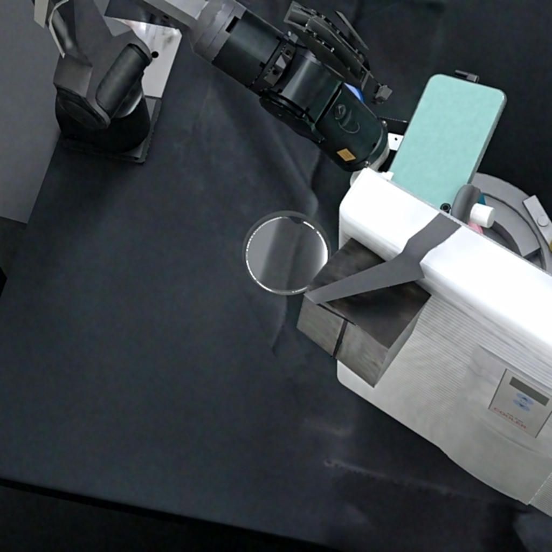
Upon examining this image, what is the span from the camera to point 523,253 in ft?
5.196

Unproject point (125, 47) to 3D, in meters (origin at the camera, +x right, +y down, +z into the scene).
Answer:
(-0.153, -0.234, 1.568)

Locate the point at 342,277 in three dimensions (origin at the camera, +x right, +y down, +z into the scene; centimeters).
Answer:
(4.3, 0.1, 99.8)

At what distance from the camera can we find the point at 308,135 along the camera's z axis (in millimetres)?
1344

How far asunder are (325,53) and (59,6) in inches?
12.62

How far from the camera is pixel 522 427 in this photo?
3.792 feet

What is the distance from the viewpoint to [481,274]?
3.207 feet

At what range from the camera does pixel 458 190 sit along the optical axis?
135.6 centimetres

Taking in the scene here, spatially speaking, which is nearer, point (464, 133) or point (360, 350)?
point (360, 350)

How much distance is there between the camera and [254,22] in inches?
51.35

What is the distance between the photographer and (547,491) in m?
1.282

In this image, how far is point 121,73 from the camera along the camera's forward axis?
1.566 meters

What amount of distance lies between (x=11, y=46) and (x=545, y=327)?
0.957m

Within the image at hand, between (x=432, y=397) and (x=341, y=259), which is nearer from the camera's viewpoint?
(x=341, y=259)

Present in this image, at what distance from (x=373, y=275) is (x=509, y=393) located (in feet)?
0.586

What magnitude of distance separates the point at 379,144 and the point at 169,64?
1.394ft

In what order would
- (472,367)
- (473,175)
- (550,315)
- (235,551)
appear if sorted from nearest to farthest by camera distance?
(550,315) < (472,367) < (473,175) < (235,551)

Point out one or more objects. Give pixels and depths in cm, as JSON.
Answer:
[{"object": "petri dish", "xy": [277, 239], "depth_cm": 165.8}, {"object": "white incubator", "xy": [478, 321], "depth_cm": 100.3}]
